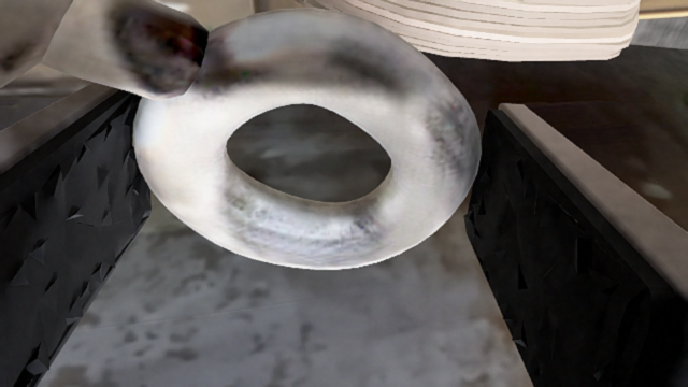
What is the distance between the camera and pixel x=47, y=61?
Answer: 67 millimeters
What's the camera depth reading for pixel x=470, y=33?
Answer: 154 millimeters
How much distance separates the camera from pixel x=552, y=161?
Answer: 68 millimeters
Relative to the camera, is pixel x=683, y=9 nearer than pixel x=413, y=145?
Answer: no
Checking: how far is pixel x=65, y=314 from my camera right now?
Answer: 64 millimeters
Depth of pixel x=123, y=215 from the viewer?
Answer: 81 millimeters
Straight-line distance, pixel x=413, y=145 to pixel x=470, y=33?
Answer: 85 millimeters
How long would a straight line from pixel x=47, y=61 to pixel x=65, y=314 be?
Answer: 30 millimeters
